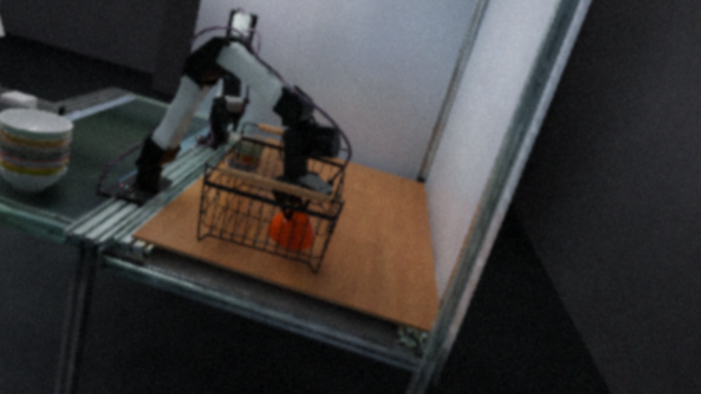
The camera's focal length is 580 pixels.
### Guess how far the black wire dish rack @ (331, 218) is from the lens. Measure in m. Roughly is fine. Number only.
1.3

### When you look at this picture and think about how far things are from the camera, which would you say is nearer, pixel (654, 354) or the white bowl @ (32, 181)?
white bowl @ (32, 181)

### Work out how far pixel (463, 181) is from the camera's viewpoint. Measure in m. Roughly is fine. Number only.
1.6

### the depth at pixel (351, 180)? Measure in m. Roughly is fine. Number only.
2.1

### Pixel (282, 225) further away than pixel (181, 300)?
No.

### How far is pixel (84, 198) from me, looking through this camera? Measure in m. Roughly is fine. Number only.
1.4

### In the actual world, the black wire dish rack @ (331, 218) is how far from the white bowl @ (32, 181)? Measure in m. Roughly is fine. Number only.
0.7

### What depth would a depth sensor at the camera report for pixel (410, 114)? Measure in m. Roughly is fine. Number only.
2.3

